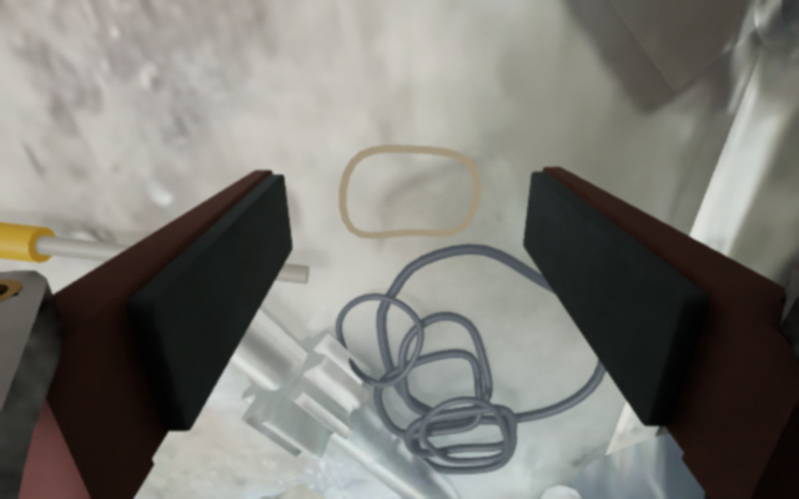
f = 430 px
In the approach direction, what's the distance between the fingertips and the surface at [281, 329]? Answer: 0.6 inches.
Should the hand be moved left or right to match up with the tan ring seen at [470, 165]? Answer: Right.
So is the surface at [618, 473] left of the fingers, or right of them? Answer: Right.
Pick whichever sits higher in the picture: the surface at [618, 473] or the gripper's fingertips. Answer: The gripper's fingertips.
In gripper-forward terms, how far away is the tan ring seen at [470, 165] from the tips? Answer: 0.9 inches.
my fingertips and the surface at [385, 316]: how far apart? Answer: 2.1 inches.
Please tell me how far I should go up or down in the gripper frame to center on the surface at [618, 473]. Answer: Down: 4.4 inches.
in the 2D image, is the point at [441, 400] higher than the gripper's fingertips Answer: Nope.
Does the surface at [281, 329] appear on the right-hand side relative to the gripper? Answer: Nope.
